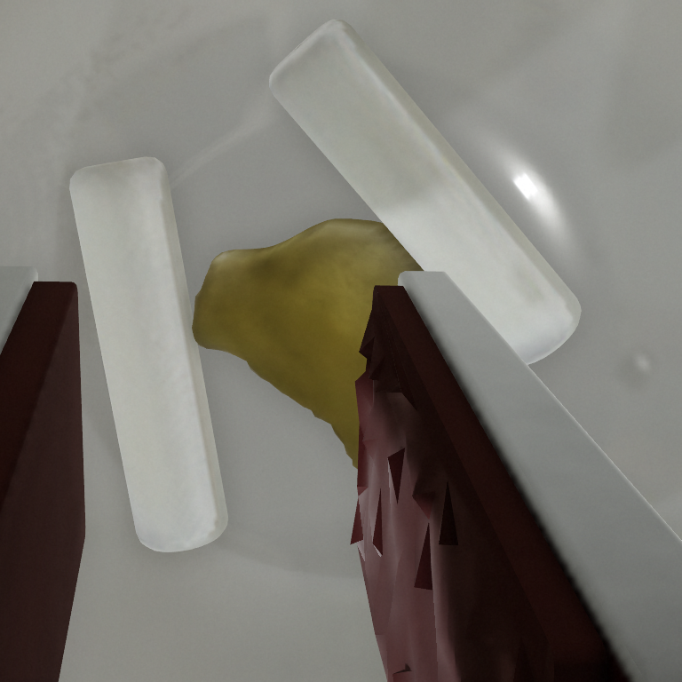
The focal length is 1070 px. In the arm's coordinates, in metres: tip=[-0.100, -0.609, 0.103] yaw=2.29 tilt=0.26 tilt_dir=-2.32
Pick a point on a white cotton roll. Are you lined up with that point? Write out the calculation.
White cotton roll: pixel (160, 319)
Going straight down, the gripper lands at: (218, 350)
Offset right in the picture ≈ -0.006 m
Offset up in the picture ≈ 0.005 m
Picture right, in the arm's axes = (cos(yaw), sin(yaw)) = (cos(2.29), sin(2.29)) = (-0.659, 0.752)
Picture up, in the arm's axes = (-sin(yaw), cos(yaw)) = (-0.752, -0.659)
Move = offset right · picture right + offset up · picture up = -0.006 · (-0.659, 0.752) + 0.005 · (-0.752, -0.659) = (0.000, -0.008) m
New position = tip + move = (-0.100, -0.609) + (0.000, -0.008) = (-0.100, -0.617) m
Length of the move = √(0.000² + (-0.008)²) = 0.008 m
Lined up (within 0.02 m)? 0.008 < 0.02, so yes
